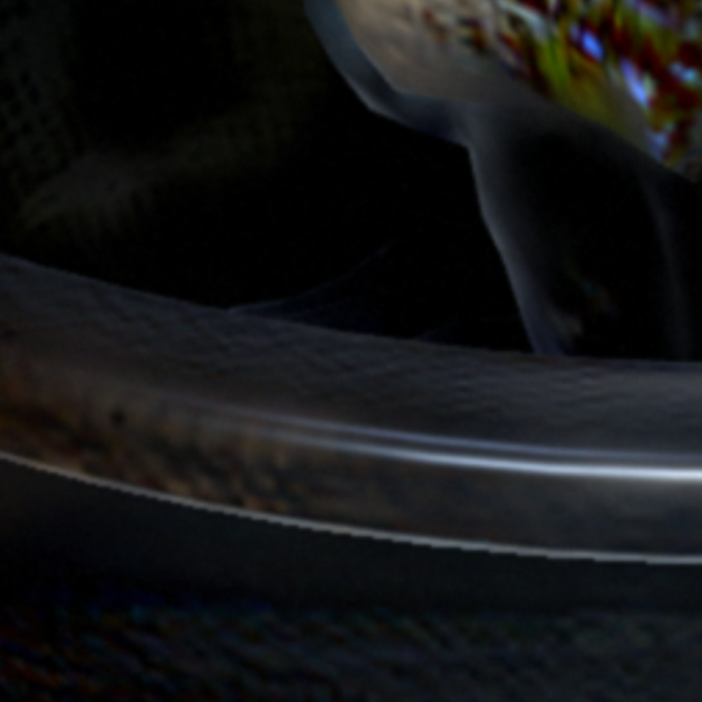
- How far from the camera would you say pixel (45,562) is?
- 0.375 metres
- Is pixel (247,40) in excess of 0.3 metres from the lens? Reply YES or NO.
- YES
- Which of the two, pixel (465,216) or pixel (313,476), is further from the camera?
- pixel (465,216)
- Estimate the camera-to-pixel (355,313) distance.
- 0.549 metres
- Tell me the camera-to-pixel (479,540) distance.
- 0.343 metres
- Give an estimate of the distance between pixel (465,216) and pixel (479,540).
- 0.259 metres
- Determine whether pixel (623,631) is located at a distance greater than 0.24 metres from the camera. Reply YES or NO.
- YES
